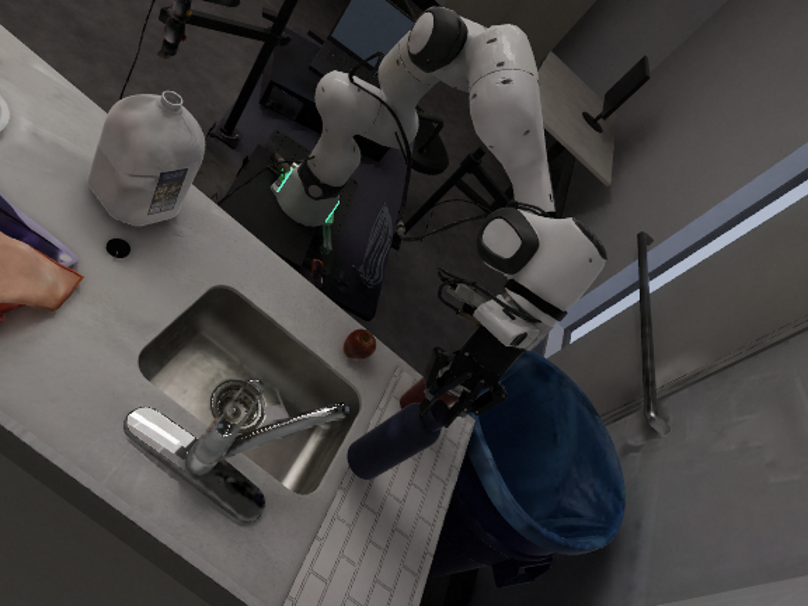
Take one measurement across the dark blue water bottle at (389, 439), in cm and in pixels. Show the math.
Actual size ≈ 6.8 cm
Edge pixels: (380, 424), (403, 460)
Apparent size = √((403 - 380)² + (460 - 424)²) = 43 px
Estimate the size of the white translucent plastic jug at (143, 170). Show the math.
Actual size ≈ 25.0 cm
Edge pixels: (126, 222), (170, 91)
Apparent size = √((170 - 126)² + (222 - 91)²) = 138 px
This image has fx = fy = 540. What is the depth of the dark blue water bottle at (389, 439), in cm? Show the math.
Depth = focal length × actual size / apparent size = 540 × 6.8 / 43 = 85.4 cm
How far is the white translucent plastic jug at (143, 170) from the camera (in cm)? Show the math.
Depth = focal length × actual size / apparent size = 540 × 25.0 / 138 = 97.8 cm
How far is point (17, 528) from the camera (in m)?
0.758
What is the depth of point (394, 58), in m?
1.068
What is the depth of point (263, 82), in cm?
171.4
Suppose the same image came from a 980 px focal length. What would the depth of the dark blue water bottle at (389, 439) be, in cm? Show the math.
Depth = focal length × actual size / apparent size = 980 × 6.8 / 43 = 155.0 cm
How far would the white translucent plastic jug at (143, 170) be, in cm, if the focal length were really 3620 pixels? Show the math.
Depth = focal length × actual size / apparent size = 3620 × 25.0 / 138 = 655.8 cm
